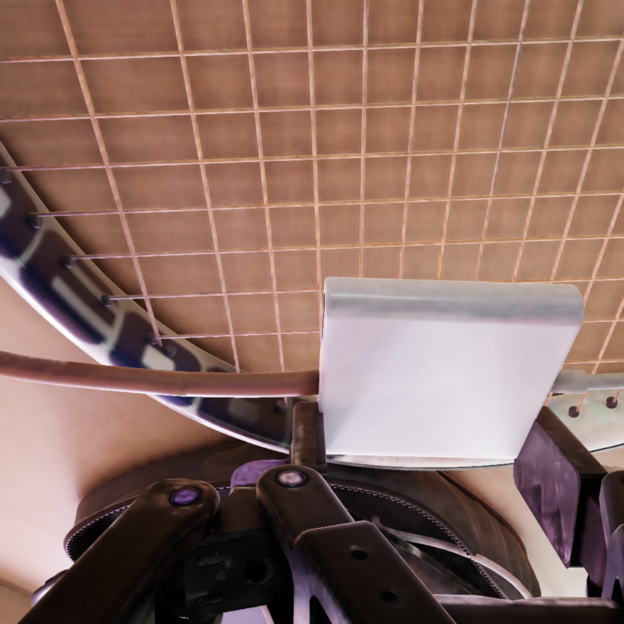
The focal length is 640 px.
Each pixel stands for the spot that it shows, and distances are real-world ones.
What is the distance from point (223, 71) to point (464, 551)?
0.653 ft

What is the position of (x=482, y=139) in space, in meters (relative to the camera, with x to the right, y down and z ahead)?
(0.043, -0.043, 0.162)

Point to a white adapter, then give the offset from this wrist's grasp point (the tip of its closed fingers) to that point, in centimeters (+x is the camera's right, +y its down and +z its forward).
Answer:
(496,359), offset (1.2, -2.1, -2.8)

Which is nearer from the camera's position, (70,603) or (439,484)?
(70,603)

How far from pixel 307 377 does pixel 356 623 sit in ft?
0.267

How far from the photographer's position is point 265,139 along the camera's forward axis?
160 millimetres

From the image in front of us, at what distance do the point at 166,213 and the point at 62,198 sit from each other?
0.027m

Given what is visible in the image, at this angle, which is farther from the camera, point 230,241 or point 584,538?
point 230,241

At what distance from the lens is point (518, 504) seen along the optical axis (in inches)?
11.36

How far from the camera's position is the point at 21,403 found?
23.0cm

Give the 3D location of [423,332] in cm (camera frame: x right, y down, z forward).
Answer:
(2.3, 0.4, 13.0)

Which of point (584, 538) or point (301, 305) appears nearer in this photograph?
point (584, 538)

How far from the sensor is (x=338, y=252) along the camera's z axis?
0.610 feet

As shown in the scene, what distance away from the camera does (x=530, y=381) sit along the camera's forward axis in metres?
0.141

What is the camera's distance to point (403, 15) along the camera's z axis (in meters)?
0.140

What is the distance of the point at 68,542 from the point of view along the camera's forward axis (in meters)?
0.260

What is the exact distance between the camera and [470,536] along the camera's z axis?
25.4 cm

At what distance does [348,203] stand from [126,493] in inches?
6.09
